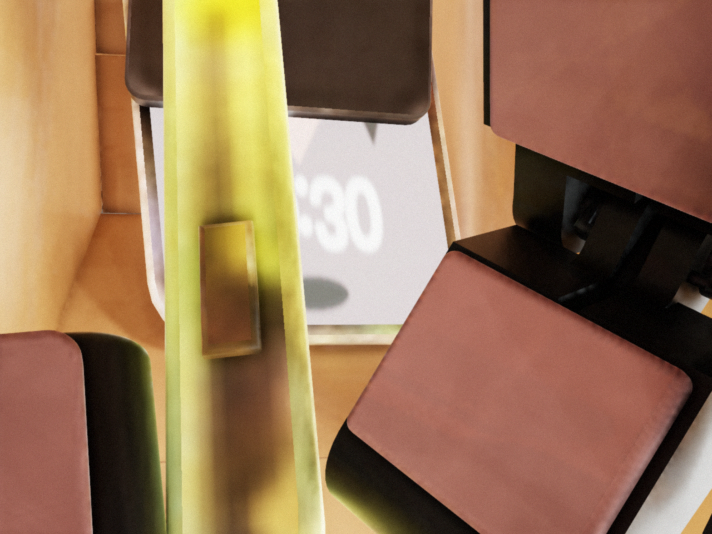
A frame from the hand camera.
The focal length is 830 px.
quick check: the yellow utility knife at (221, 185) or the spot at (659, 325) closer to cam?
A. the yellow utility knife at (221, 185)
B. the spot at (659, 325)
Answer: B
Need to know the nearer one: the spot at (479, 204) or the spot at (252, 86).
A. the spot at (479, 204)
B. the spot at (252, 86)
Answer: B
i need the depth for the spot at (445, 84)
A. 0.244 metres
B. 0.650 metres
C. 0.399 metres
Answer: A
